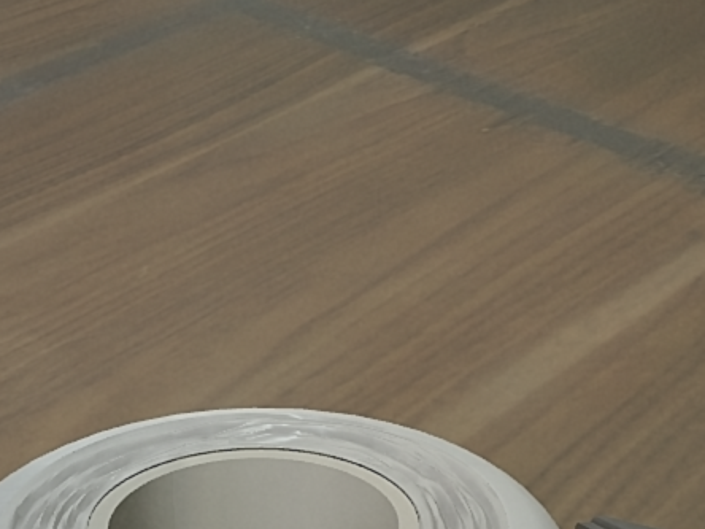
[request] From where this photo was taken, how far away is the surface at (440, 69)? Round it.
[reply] Approximately 66 cm.
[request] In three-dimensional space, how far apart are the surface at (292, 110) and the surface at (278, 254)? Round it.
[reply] Close to 10 cm.
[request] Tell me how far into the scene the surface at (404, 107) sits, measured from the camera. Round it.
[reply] I'd estimate 63 cm.
